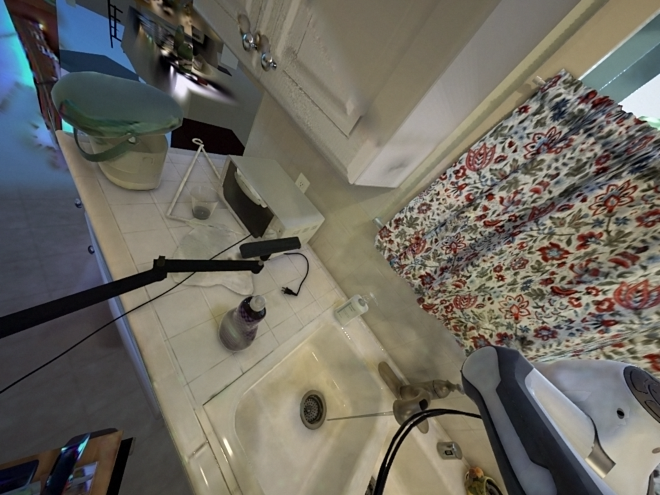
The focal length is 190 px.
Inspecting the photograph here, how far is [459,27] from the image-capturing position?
25.1 cm

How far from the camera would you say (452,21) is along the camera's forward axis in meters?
0.253

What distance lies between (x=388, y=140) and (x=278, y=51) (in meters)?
0.335

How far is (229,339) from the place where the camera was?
1.602 ft

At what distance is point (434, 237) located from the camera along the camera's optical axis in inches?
21.34

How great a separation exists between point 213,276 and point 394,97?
639 millimetres

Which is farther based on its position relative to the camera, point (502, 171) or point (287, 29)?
point (502, 171)

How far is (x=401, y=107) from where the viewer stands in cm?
30.9

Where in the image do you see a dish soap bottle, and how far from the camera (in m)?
[236,325], 0.428 m

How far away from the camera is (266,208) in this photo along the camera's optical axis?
25.76 inches

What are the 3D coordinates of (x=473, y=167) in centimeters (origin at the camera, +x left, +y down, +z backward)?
(-35.2, -19.7, -47.5)

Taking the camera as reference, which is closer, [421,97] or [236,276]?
[421,97]

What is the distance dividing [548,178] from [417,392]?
67.5 cm

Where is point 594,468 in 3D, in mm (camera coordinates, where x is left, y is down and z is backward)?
(-289, 241, -211)

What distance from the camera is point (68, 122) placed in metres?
0.469

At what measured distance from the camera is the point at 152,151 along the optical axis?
70.5 cm

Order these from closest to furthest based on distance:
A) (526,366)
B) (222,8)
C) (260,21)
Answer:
(526,366)
(260,21)
(222,8)

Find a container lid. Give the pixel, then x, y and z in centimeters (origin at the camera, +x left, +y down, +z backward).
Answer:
(117,101), at (55.7, -38.3, -50.8)

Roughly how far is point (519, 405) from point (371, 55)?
51.3cm
